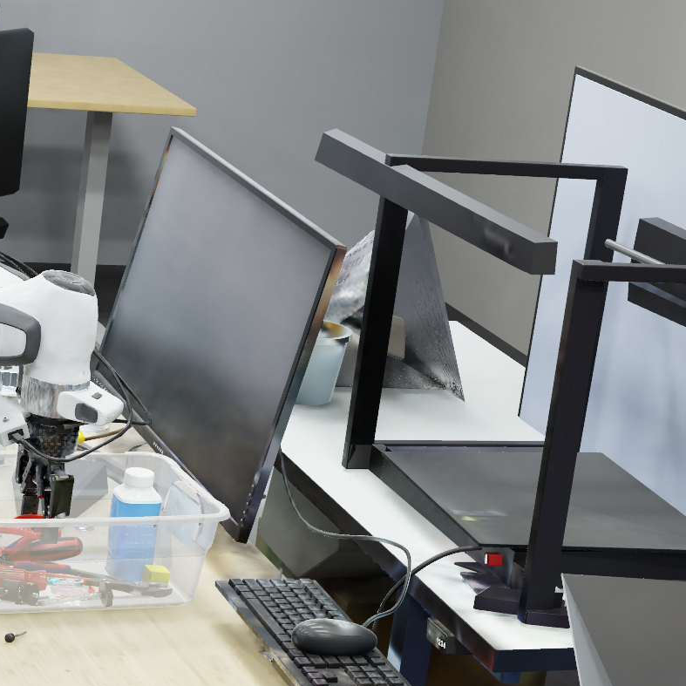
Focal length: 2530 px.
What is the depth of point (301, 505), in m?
4.47
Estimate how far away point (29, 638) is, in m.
3.19
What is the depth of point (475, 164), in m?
3.68
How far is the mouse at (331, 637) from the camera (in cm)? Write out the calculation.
True size: about 10.7 cm
Opposite edges: (291, 637), (376, 637)
Size in pixels = 376 - 291 = 85 px
Distance = focal length * true size / size in pixels = 2530 * 10.7 / 85 = 318.5 cm
